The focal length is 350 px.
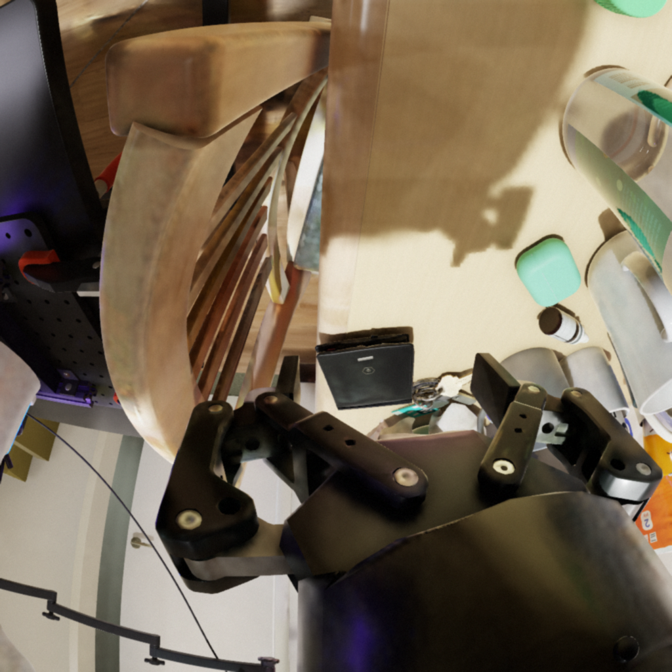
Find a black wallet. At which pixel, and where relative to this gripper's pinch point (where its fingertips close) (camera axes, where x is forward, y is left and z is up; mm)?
[353, 365], offset (123, 10, -12)

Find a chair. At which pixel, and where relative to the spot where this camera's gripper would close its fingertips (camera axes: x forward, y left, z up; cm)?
(168, 124), offset (-10.4, 6.9, 6.9)

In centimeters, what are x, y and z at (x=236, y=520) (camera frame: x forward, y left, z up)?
(6.7, 2.2, -4.0)

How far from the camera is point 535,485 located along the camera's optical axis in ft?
0.248

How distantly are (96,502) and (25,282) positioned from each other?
156.4 cm

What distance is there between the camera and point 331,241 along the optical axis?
22.6 centimetres

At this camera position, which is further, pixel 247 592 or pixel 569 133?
pixel 247 592

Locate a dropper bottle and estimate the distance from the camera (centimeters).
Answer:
(566, 331), 26.2 centimeters

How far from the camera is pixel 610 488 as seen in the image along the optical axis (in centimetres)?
7.2

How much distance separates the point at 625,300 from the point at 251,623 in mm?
1904

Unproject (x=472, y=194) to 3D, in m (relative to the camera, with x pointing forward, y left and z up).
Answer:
(0.191, -0.084, 0.087)

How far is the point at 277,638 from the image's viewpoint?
3.187 ft

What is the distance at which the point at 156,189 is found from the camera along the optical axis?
0.275 feet

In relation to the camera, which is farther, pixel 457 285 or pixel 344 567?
pixel 457 285

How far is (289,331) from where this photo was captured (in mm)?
1562

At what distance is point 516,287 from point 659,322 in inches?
4.79

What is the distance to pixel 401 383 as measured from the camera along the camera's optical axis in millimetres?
328

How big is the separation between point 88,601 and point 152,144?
73.63 inches

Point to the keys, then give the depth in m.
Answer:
(449, 390), 0.359 m

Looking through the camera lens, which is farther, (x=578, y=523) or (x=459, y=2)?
(x=459, y=2)

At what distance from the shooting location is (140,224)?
91mm
